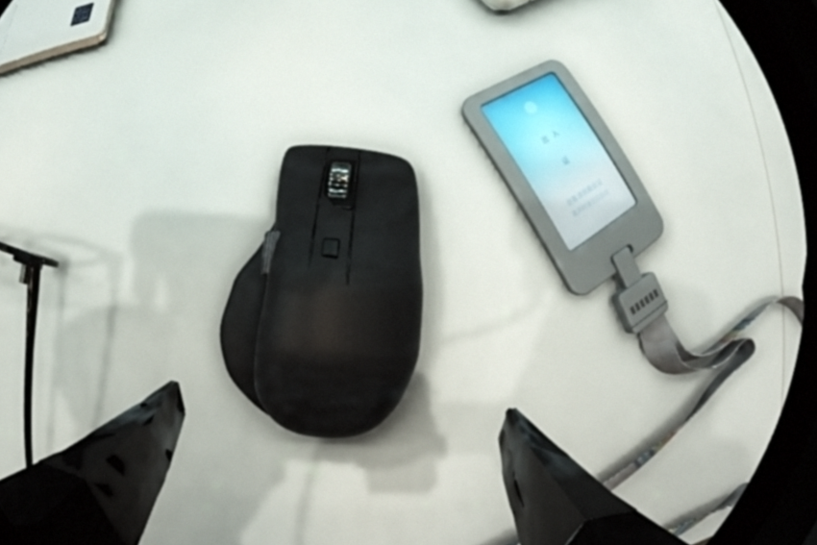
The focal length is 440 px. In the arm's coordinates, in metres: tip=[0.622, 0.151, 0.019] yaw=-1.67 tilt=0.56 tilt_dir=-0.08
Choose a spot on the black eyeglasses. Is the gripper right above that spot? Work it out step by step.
Black eyeglasses: at (33, 269)
Spot straight below the gripper: (347, 392)
Gap right in the picture ≈ -0.138 m
Gap up in the picture ≈ 0.029 m
Picture right, in the arm's axes = (cos(yaw), sin(yaw)) = (cos(-1.67), sin(-1.67)) = (-0.099, -0.995)
Picture up, in the arm's axes = (-sin(yaw), cos(yaw)) = (0.995, -0.099)
Move = gap right × picture right + gap up × picture up = -0.138 × (-0.099, -0.995) + 0.029 × (0.995, -0.099) = (0.043, 0.134) m
Goal = tip + move = (0.622, 0.151) + (0.043, 0.134) = (0.665, 0.285) m
Distance to move = √(0.043² + 0.134²) = 0.141 m
Lined up (within 0.02 m)? 0.141 ≥ 0.02, so no
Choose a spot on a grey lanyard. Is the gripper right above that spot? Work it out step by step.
Grey lanyard: at (597, 236)
Spot straight below the gripper: (347, 392)
Gap right in the picture ≈ 0.115 m
Gap up in the picture ≈ 0.070 m
Picture right, in the arm's axes = (cos(yaw), sin(yaw)) = (cos(-1.67), sin(-1.67)) = (-0.099, -0.995)
Picture up, in the arm's axes = (-sin(yaw), cos(yaw)) = (0.995, -0.099)
Move = gap right × picture right + gap up × picture up = 0.115 × (-0.099, -0.995) + 0.070 × (0.995, -0.099) = (0.058, -0.121) m
Goal = tip + move = (0.622, 0.151) + (0.058, -0.121) = (0.680, 0.030) m
Distance to move = √(0.058² + (-0.121)²) = 0.134 m
Lined up (within 0.02 m)? 0.134 ≥ 0.02, so no
